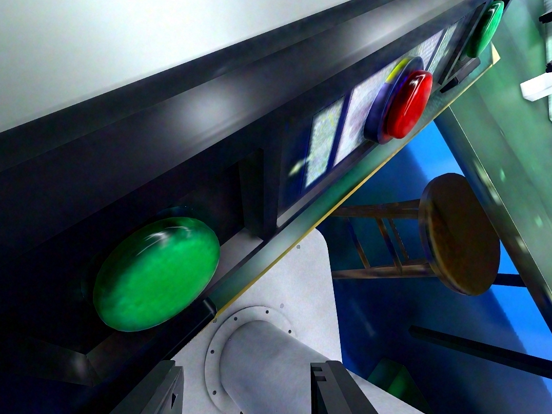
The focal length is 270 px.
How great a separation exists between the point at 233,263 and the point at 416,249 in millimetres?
1606

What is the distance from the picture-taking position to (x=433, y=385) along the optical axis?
1398mm

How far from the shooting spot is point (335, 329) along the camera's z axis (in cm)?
80.4

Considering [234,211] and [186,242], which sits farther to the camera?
[234,211]

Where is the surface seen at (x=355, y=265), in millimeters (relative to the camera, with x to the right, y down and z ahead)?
(374, 275, 1290)

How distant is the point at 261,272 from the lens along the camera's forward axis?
151 mm

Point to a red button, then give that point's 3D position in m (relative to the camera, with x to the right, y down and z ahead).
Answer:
[403, 117], at (0.067, -0.048, 0.142)

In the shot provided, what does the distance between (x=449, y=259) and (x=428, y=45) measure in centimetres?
63.3

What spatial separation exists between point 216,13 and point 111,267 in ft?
0.220

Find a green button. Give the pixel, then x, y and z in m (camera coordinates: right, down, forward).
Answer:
(149, 289), at (-0.037, 0.024, 0.076)

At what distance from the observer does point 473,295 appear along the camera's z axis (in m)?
0.677

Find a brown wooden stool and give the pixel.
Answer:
(461, 243)

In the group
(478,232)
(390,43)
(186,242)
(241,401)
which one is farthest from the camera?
(478,232)

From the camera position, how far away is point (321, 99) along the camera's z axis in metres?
0.094

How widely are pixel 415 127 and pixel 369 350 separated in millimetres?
1274

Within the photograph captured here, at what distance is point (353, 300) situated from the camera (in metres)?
1.252

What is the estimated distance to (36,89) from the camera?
0.040 metres

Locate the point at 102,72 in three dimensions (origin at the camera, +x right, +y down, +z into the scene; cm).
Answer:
(-3.1, -2.4, 4.5)

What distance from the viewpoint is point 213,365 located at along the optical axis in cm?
62.2

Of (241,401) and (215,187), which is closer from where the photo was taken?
(215,187)
